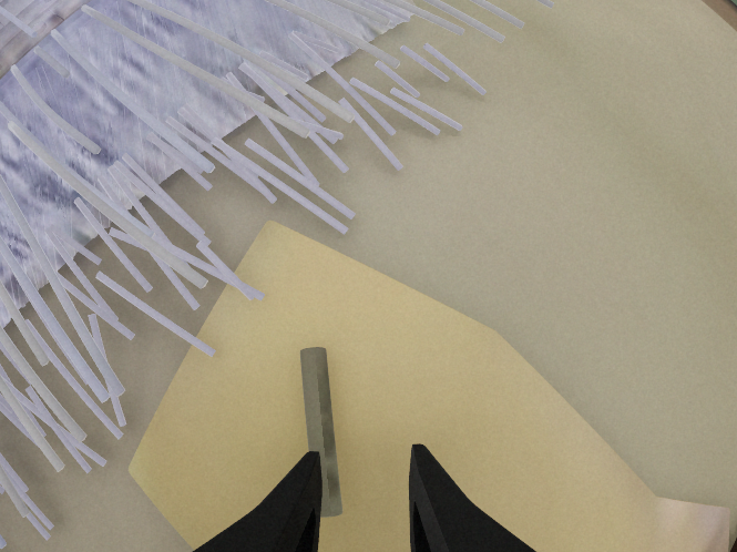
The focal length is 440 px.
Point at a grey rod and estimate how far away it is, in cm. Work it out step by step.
Location: (325, 443)
Edges: (312, 347), (329, 516)
Size in the image = sqrt((329 - 312)**2 + (516 - 347)**2) = 170 px
Real size ~ 4.9 cm
Distance from the camera = focal length * real size / size in the image = 440 * 4.9 / 170 = 12.7 cm
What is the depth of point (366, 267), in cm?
14.2
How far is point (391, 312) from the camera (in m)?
0.138
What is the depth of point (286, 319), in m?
0.138
